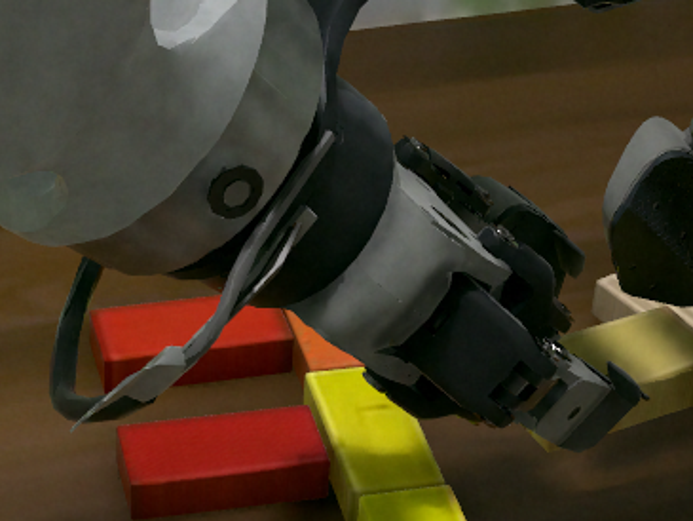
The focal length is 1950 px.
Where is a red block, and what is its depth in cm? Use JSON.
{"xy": [177, 478], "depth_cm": 57.3}
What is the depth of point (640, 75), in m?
0.818
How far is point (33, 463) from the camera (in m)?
0.598
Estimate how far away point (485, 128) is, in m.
0.775
